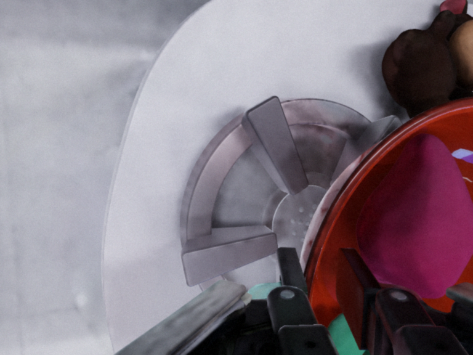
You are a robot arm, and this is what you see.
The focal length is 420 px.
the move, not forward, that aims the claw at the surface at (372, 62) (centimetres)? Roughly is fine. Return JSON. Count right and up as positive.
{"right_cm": 4, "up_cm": 8}
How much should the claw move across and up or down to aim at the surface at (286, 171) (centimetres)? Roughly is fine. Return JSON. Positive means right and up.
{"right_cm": -1, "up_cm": 3}
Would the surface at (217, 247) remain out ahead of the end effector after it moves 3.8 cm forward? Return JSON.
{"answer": false}
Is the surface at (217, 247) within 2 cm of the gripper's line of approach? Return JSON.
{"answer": false}
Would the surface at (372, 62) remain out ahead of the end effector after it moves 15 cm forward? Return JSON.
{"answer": false}
